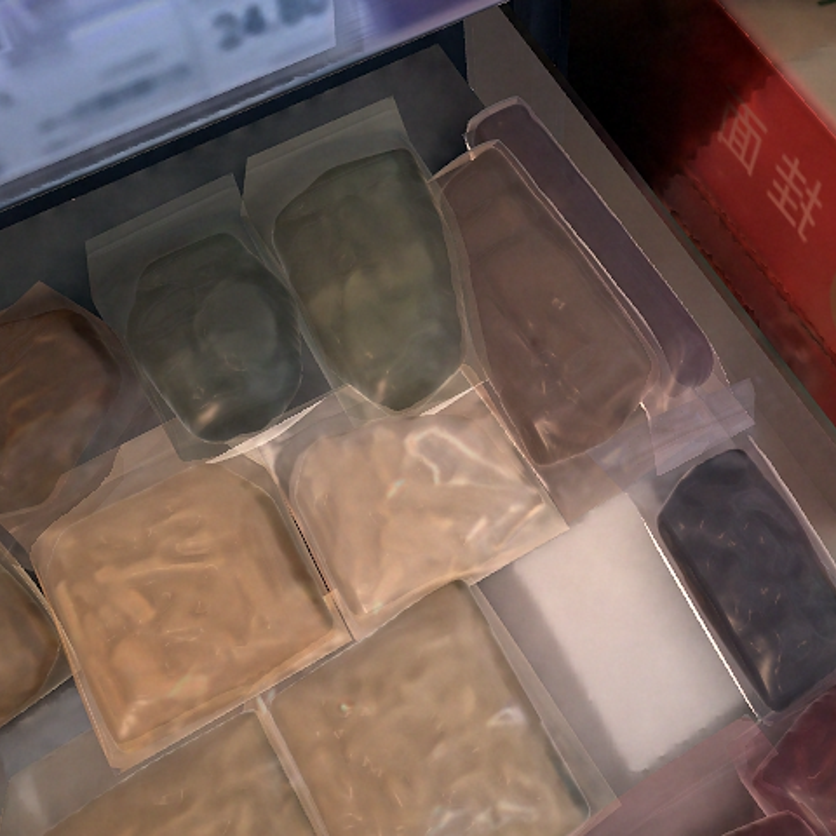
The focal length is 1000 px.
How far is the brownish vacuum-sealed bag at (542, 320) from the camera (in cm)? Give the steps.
Actual size ~ 8.2 cm
Edges: (475, 367), (607, 276)
Apparent size = sqrt((607 - 475)**2 + (367 - 276)**2) = 160 px
Distance from the camera = focal length * actual size / apparent size = 1000 * 8.2 / 160 = 51.2 cm
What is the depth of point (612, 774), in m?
0.456
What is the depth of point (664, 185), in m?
0.612
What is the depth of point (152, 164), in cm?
58.9
